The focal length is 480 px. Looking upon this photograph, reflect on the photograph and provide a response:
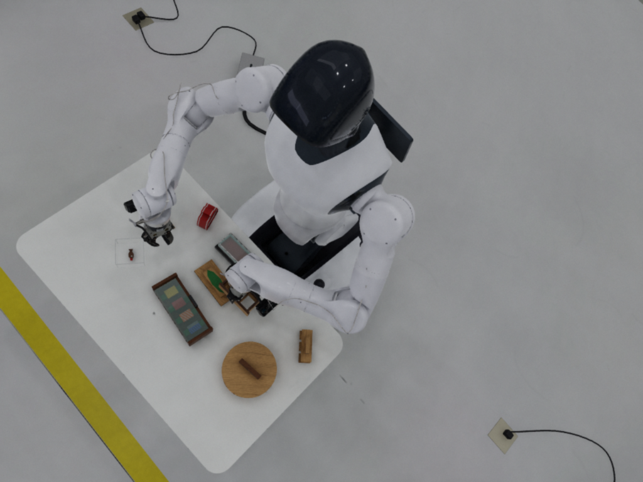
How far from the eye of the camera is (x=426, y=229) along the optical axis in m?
2.731

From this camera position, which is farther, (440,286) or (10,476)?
(440,286)

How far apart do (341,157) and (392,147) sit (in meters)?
0.281

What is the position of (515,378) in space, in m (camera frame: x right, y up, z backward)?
(1.042, -0.739, -2.547)

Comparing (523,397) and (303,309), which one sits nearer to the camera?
(303,309)

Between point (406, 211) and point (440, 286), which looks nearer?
point (406, 211)

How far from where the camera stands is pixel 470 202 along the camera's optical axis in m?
2.875

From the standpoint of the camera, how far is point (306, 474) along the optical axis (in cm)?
213.2

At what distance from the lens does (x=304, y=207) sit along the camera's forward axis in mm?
1234

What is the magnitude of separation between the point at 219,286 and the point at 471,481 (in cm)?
163.9

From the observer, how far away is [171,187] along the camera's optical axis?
130.3 cm

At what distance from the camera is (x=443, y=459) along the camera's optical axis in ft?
7.565

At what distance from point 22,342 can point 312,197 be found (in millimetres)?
1616

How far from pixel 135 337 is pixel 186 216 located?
0.449m

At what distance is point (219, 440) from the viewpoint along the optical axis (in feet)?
4.848

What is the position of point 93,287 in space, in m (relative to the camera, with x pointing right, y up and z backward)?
(-0.740, -0.152, -1.543)

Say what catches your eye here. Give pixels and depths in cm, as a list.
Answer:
- presser (303, 357): 158.8 cm
- clear box (139, 259): 160.6 cm
- band (205, 222): 165.9 cm
- tub lid (256, 376): 150.2 cm
- cover (234, 247): 165.2 cm

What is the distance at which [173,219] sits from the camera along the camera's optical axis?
168.3cm
